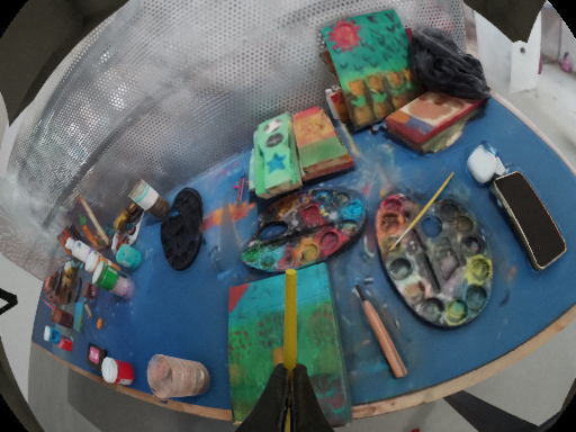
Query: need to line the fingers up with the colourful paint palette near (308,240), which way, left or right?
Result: right
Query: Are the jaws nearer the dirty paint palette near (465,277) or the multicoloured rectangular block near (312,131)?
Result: the dirty paint palette
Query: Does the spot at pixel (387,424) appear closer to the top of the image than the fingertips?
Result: no
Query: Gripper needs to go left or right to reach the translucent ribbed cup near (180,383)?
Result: left
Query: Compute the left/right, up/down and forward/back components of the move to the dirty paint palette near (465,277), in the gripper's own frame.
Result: 21.2 cm right, 4.9 cm down, 14.2 cm forward
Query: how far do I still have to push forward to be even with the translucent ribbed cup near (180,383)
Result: 9.8 cm
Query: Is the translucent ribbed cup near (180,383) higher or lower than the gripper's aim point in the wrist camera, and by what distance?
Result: 19.9 cm down
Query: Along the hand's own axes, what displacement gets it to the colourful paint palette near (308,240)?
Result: 1.9 cm right, 4.6 cm down, 26.9 cm forward
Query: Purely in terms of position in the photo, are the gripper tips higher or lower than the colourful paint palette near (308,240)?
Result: lower
